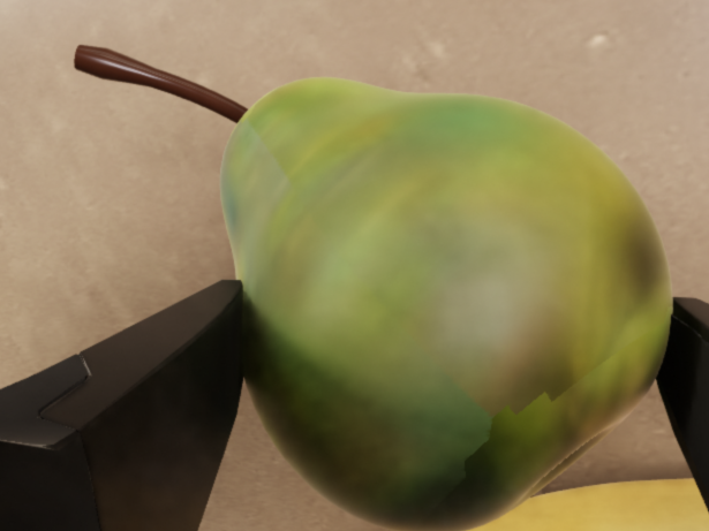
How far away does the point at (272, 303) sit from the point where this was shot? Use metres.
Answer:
It's about 0.10 m away.
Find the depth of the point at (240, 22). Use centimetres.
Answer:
It's about 20 cm away.
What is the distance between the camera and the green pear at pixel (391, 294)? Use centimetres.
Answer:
It's roughly 8 cm from the lens.
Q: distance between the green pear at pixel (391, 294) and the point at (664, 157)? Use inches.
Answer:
Around 4 in.
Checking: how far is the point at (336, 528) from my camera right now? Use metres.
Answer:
Estimated at 0.23 m.
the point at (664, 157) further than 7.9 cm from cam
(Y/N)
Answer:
Y
